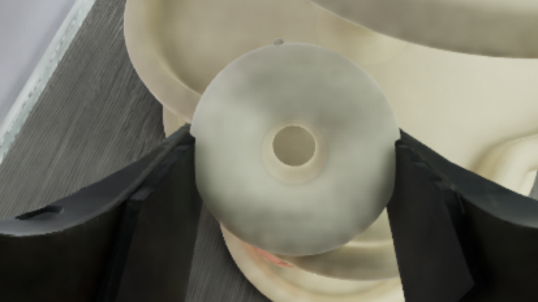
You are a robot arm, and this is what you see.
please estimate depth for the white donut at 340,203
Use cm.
Its depth is about 12.4 cm.
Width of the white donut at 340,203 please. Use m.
The white donut at 340,203: about 0.061 m.
